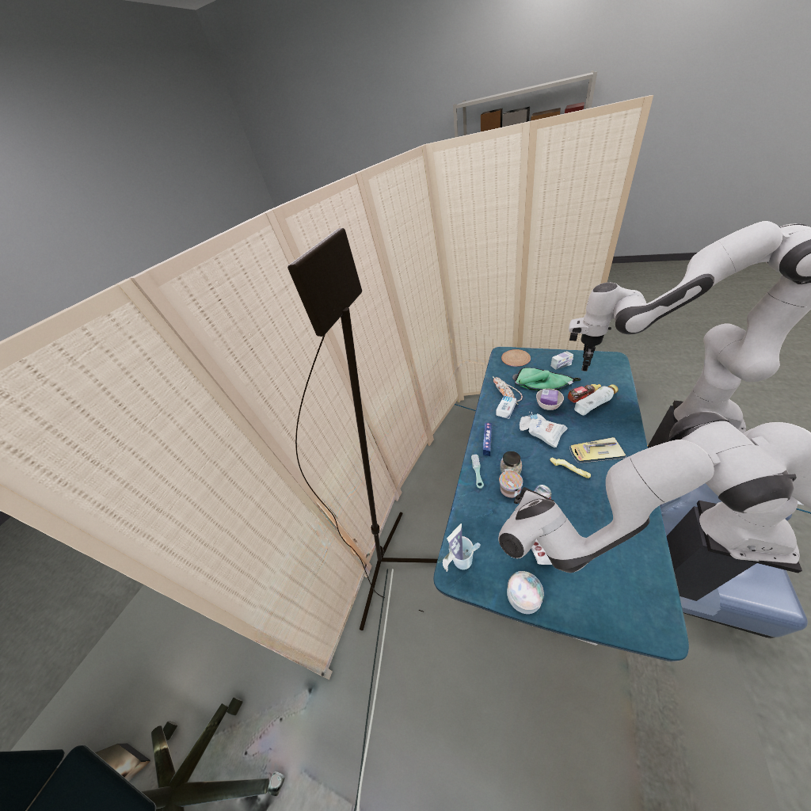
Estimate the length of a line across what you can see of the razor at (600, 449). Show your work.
Real span ≈ 19.4 cm
Endpoints: (571, 453), (620, 447)
Span in the image = √((620 − 571)² + (453 − 447)²) = 49 px
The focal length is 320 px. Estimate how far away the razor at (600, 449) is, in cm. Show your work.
Depth = focal length × real span ÷ span in the image = 320 × 19.4 ÷ 49 = 126.7 cm
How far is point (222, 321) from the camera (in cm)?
89.1
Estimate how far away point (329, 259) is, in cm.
69.7
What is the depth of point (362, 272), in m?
1.40
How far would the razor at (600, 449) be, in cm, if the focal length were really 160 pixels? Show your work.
Depth = focal length × real span ÷ span in the image = 160 × 19.4 ÷ 49 = 63.3 cm
